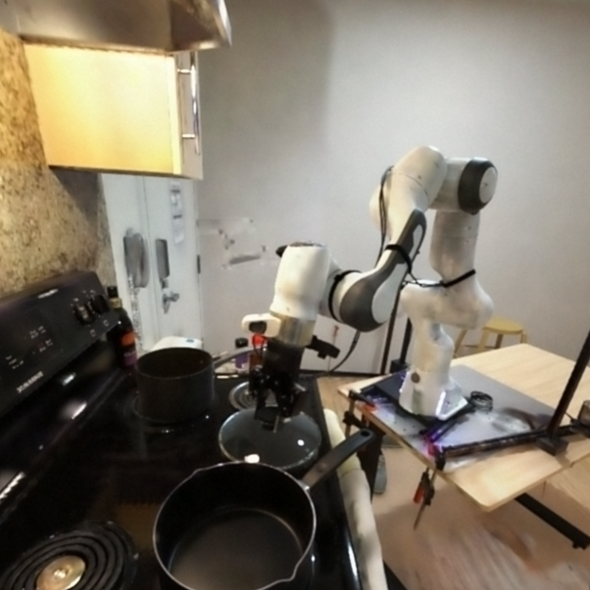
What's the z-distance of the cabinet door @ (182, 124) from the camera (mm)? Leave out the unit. 904
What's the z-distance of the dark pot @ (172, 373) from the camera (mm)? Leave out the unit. 900
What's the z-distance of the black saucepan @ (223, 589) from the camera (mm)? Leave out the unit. 397
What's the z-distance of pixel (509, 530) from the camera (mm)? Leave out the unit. 1504
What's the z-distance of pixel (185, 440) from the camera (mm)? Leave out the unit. 709
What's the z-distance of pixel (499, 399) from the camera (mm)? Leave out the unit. 1215
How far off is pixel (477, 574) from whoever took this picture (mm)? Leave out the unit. 1283
